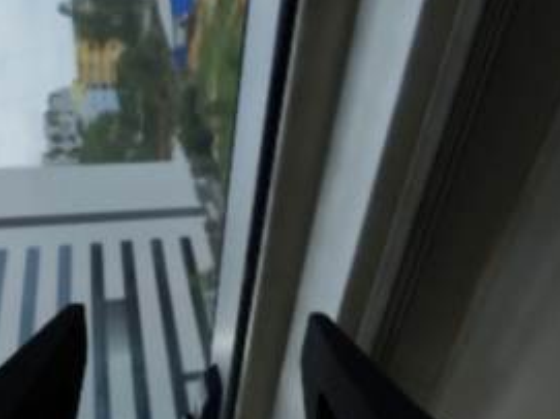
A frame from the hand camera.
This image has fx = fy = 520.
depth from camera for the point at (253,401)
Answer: 47.2 cm
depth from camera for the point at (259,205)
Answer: 36.6 cm
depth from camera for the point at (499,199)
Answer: 33.3 cm
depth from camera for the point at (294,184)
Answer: 35.1 cm
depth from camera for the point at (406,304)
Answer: 36.3 cm
